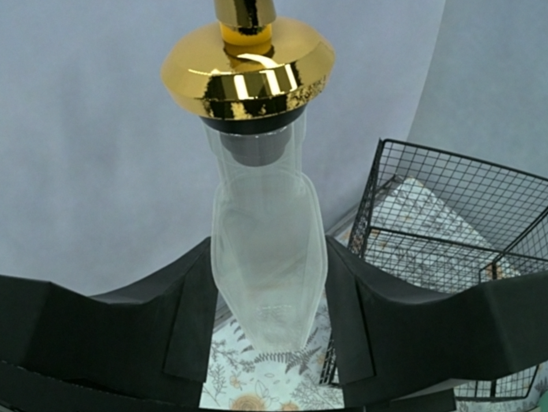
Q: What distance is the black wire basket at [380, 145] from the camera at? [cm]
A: The depth is 29.1 centimetres.
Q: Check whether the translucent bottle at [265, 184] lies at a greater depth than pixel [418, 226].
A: Nope.
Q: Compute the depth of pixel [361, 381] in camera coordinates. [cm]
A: Roughly 8.4 centimetres from the viewpoint.
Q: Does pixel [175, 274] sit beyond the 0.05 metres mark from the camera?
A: Yep.
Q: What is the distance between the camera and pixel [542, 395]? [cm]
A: About 30.2 centimetres from the camera.
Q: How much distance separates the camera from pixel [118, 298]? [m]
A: That's 0.064 metres.
